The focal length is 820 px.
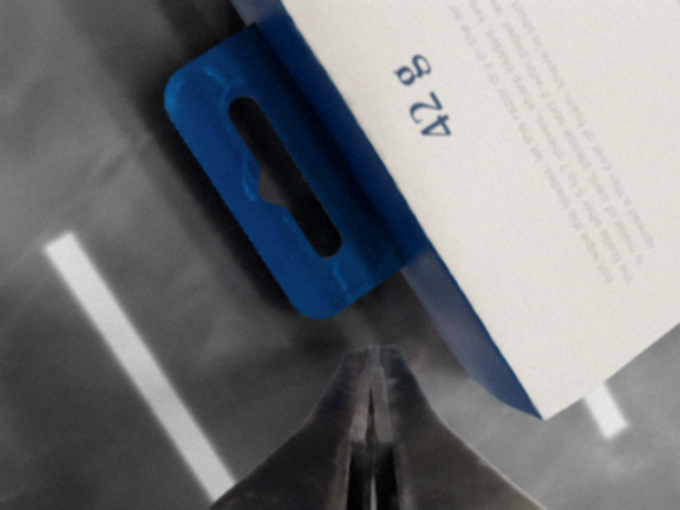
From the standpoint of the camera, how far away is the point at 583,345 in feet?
0.449

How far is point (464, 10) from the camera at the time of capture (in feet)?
0.419

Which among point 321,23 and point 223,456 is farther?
point 223,456

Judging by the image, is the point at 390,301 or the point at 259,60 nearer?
the point at 259,60

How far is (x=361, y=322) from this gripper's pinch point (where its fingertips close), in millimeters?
18

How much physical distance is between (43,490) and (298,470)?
0.255ft

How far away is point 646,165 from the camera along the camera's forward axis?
13.7 cm

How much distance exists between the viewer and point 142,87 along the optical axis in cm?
14.9

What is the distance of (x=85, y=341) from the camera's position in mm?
150

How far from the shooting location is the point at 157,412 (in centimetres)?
15.3

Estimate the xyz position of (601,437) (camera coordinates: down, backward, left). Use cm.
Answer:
(3.9, -17.5, -5.7)

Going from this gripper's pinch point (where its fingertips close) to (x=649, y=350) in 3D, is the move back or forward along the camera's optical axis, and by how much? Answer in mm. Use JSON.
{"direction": "forward", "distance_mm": 33}

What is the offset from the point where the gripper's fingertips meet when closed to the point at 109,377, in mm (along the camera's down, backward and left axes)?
(7, -8, 48)

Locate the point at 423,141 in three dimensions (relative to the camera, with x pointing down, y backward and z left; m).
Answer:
(-0.018, -0.128, -0.013)

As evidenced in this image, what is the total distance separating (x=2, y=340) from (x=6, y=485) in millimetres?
27

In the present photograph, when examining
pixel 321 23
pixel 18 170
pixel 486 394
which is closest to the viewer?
pixel 321 23

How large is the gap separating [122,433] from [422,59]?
0.285 feet

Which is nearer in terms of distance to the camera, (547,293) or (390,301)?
(547,293)

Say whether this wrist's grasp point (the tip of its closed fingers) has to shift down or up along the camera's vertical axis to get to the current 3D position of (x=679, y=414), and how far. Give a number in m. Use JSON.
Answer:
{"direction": "down", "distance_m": 0.020}

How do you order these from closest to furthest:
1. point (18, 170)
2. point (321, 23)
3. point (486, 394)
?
1. point (321, 23)
2. point (18, 170)
3. point (486, 394)

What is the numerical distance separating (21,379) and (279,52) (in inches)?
2.92

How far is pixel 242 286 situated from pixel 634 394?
0.089m

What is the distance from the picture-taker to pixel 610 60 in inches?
5.30

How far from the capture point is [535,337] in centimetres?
13.5

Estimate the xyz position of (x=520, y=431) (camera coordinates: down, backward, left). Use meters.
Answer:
(0.037, -0.171, -0.038)

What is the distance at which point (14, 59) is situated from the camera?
143 millimetres

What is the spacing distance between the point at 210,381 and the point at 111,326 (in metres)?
0.021
